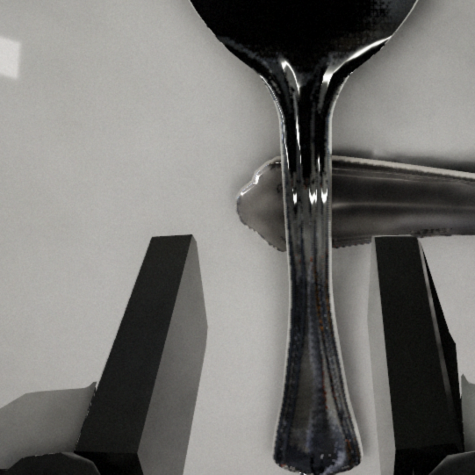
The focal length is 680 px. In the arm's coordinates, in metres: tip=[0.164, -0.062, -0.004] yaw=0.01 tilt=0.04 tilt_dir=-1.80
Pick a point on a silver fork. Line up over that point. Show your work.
Silver fork: at (283, 22)
Where the gripper would land: (298, 186)
Offset right in the picture ~ -0.002 m
Offset up in the picture ~ 0.028 m
Picture right, in the arm's axes = (cos(yaw), sin(yaw)) = (cos(0.01), sin(0.01)) = (1.000, 0.010)
Picture up, in the arm's axes = (-sin(yaw), cos(yaw)) = (-0.010, 1.000)
Move = offset right * picture right + offset up * picture up = -0.002 * (1.000, 0.010) + 0.028 * (-0.010, 1.000) = (-0.002, 0.028) m
New position = tip + move = (0.164, -0.062) + (-0.002, 0.028) = (0.162, -0.034) m
Length of the move = sqrt((-0.002)**2 + 0.028**2) = 0.028 m
Lined up to begin with (within 0.02 m)? 0.028 >= 0.02, so no
